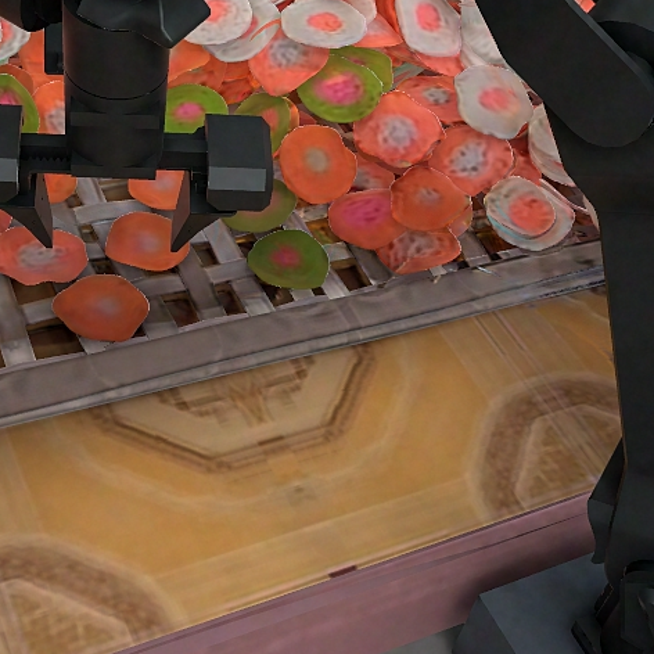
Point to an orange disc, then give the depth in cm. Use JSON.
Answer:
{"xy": [394, 122], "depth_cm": 89.3}

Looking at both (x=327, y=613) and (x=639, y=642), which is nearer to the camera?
(x=639, y=642)

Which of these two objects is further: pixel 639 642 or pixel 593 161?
pixel 639 642

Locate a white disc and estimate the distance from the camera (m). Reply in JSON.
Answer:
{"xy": [510, 104], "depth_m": 0.910}

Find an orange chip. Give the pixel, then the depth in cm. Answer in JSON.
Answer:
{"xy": [121, 311], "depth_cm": 76.5}

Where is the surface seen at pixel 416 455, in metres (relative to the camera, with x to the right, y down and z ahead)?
(0.058, 0.083, 0.743)

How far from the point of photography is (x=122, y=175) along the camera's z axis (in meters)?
0.638

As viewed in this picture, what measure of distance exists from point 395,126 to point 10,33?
313 mm

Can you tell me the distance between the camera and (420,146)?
0.883 meters

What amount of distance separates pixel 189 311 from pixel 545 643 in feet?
1.068

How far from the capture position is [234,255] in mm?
831

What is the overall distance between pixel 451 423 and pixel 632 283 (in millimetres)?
288

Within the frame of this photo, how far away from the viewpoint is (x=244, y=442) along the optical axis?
727 mm

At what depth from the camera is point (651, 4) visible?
42.8 centimetres

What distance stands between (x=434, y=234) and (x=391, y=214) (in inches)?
1.43

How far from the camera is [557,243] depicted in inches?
35.23

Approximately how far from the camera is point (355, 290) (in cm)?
82.5

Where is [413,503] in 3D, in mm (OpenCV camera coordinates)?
(54, 111, 716)

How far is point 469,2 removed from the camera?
93.8cm

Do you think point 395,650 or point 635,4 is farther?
point 395,650
